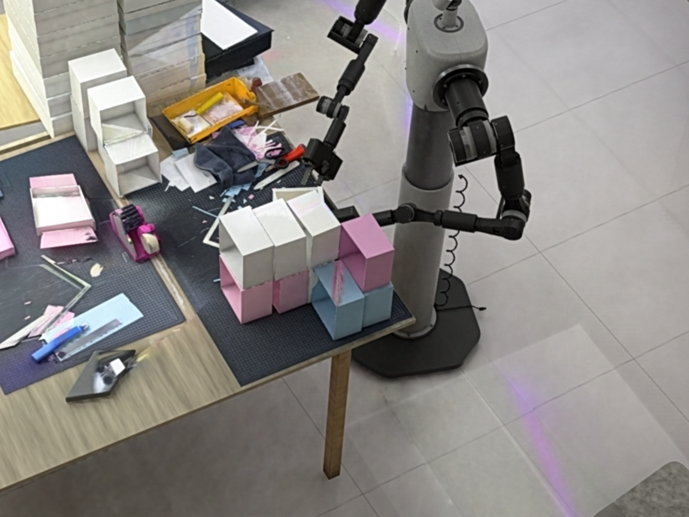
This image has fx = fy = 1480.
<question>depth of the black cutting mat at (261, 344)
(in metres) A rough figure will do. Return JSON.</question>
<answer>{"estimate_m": 4.6}</answer>
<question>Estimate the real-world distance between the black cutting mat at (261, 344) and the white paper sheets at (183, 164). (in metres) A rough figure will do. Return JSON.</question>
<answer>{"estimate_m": 0.8}</answer>
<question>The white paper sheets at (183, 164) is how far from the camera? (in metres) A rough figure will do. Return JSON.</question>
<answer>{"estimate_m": 5.0}</answer>
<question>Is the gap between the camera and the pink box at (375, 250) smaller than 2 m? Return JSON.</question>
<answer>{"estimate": false}</answer>
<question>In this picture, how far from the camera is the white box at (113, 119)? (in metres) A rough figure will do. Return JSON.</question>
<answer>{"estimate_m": 4.9}</answer>
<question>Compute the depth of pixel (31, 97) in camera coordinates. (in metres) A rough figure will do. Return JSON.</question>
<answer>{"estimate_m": 5.2}</answer>
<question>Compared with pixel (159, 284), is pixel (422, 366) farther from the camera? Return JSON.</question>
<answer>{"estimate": true}</answer>
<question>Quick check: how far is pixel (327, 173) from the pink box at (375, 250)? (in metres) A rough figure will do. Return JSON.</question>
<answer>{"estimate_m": 0.6}</answer>
